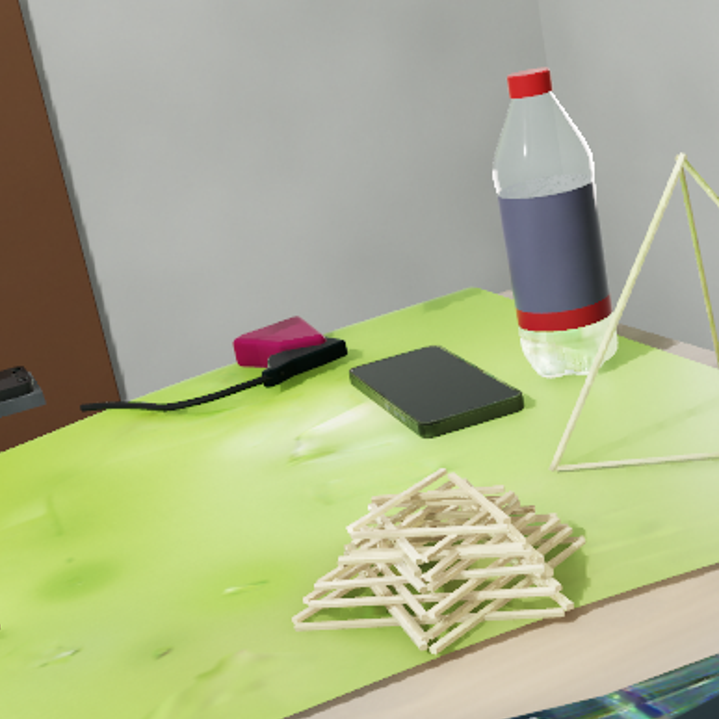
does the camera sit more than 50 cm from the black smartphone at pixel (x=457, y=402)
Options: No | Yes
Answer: Yes
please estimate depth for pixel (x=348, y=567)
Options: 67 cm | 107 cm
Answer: 67 cm
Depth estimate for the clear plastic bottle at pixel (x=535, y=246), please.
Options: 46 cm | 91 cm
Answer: 91 cm
